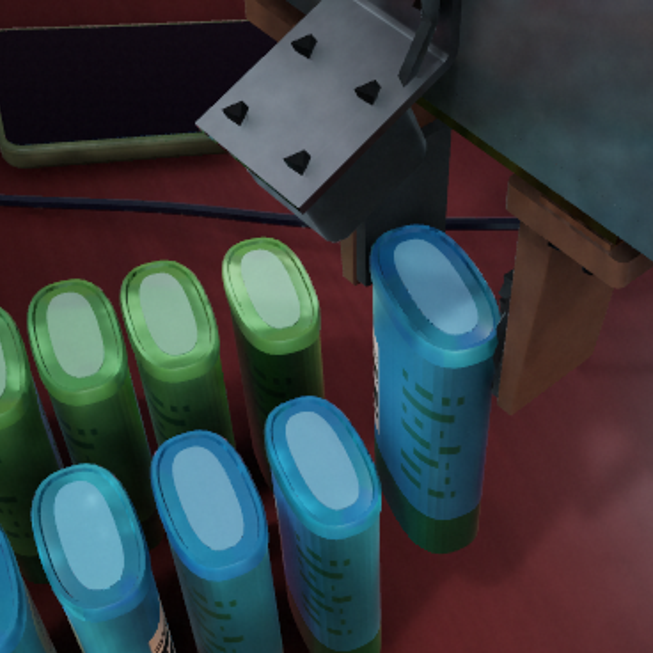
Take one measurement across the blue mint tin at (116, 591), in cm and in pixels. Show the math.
Actual size: about 2.1 cm
Edges: (64, 609), (154, 579)
Size in pixels = sqrt((154 - 64)^2 + (609 - 579)^2) = 95 px
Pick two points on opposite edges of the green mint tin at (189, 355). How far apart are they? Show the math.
Actual size: about 2.3 cm
Edges: (138, 369), (219, 348)
Size in pixels = sqrt((219 - 138)^2 + (369 - 348)^2) = 84 px
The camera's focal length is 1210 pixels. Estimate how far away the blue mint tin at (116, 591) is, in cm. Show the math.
Distance from the camera = focal length * actual size / size in pixels = 1210 * 2.1 / 95 = 26.7 cm
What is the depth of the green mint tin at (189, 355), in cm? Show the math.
Distance from the camera = focal length * actual size / size in pixels = 1210 * 2.3 / 84 = 33.1 cm
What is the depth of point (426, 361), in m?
0.253
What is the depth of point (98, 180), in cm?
45.8
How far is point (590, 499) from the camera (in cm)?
37.8
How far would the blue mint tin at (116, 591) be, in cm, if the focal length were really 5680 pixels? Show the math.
Distance from the camera = focal length * actual size / size in pixels = 5680 * 2.1 / 95 = 125.6 cm
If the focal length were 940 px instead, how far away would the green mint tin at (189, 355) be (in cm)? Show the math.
Distance from the camera = focal length * actual size / size in pixels = 940 * 2.3 / 84 = 25.7 cm
